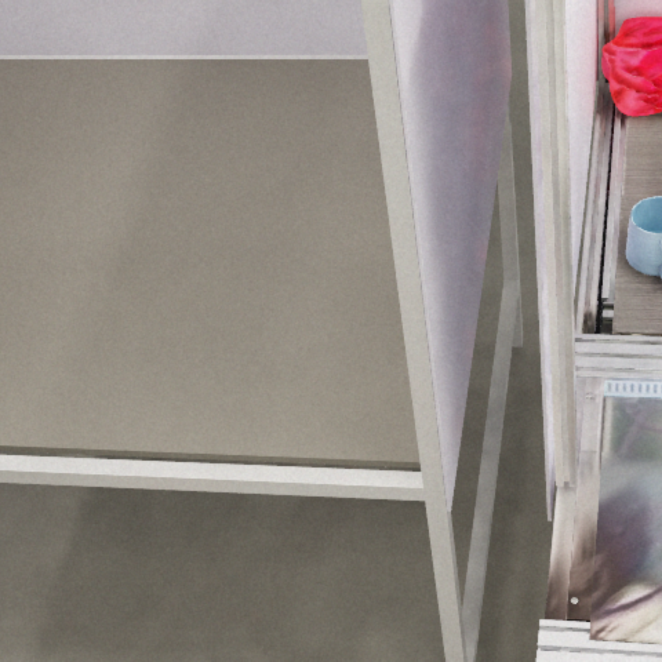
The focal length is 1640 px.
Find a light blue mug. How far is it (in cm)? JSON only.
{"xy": [659, 239], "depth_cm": 252.0}
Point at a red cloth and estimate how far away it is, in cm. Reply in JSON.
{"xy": [636, 57], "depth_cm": 290.5}
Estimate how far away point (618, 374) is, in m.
2.429
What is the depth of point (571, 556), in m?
2.202
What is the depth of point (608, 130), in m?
2.916
